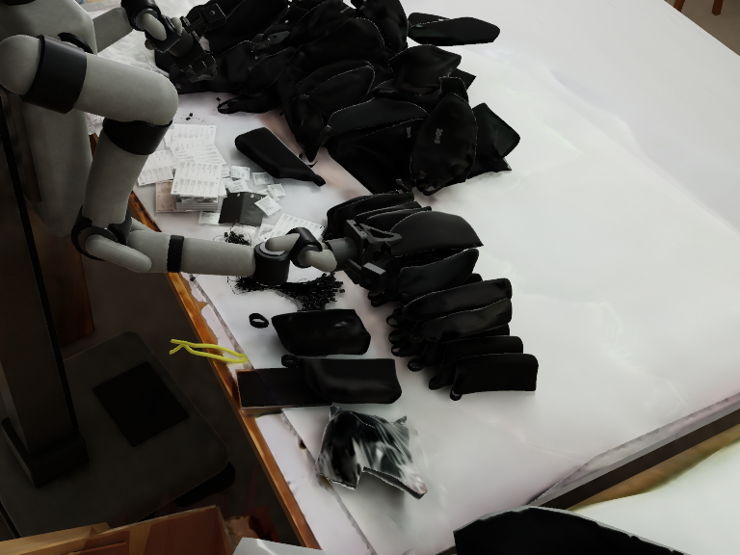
Query: which one closer to camera, the spot at [11, 74] or the spot at [679, 78]?
Result: spot at [11, 74]
Query: which one closer to camera, the black pouch seen at [243, 57] or the spot at [462, 287]?
Result: spot at [462, 287]
Query: which one closer to camera, the spot at [635, 21] or the spot at [231, 387]?
Result: spot at [231, 387]
Query: Let me know the depth of the spot at [527, 70]. Give it in m.
Result: 2.29
